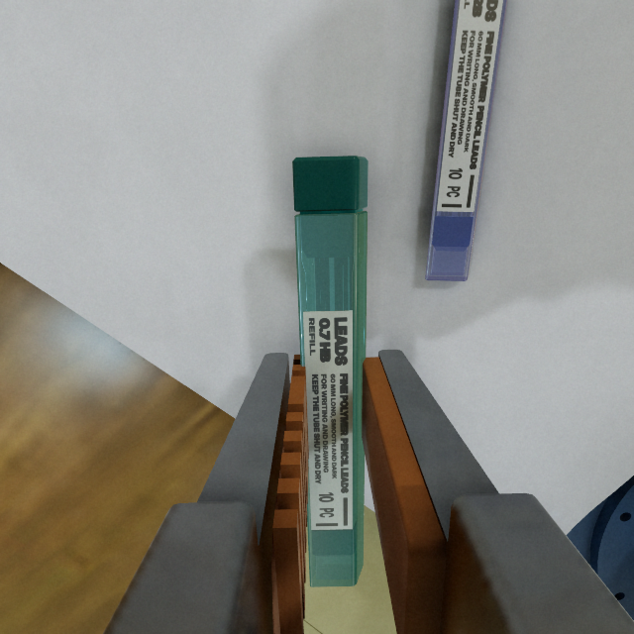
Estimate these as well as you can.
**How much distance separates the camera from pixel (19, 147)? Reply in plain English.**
Maybe 8.2 cm.

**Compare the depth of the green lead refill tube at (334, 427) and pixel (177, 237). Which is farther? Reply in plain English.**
Pixel (177, 237) lies farther out.

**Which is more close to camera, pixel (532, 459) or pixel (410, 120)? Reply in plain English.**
Looks like pixel (410, 120).

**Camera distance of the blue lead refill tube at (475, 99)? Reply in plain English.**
Close to 7.5 cm.

